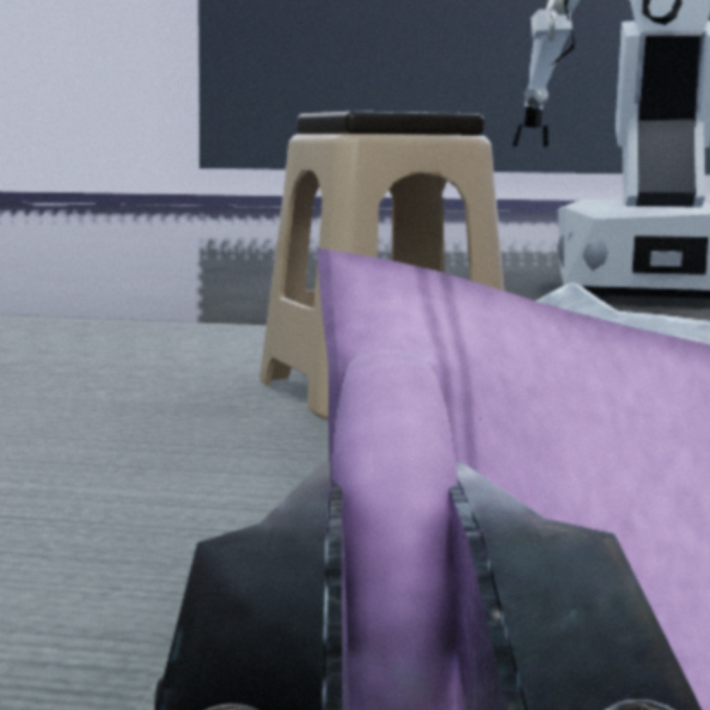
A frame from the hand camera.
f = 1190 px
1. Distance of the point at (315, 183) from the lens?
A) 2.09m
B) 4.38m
A) 2.09m
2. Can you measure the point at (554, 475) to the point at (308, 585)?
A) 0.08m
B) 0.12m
A) 0.08m
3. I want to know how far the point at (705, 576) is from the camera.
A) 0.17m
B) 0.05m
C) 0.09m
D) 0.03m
A) 0.17m
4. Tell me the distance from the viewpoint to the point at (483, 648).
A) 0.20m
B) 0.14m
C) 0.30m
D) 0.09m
D) 0.09m
